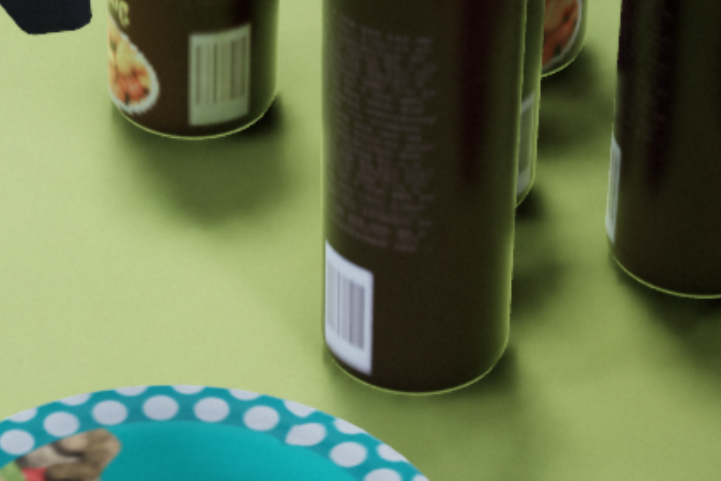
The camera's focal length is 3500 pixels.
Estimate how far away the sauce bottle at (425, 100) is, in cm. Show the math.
True size ≈ 5.0 cm
Endpoints: (320, 99), (521, 102)
Apparent size = √((521 − 320)² + (102 − 99)²) = 201 px
Depth = focal length × true size ÷ apparent size = 3500 × 5.0 ÷ 201 = 87.1 cm
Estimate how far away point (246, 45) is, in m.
0.987
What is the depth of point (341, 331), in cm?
90.1
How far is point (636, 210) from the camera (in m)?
0.927
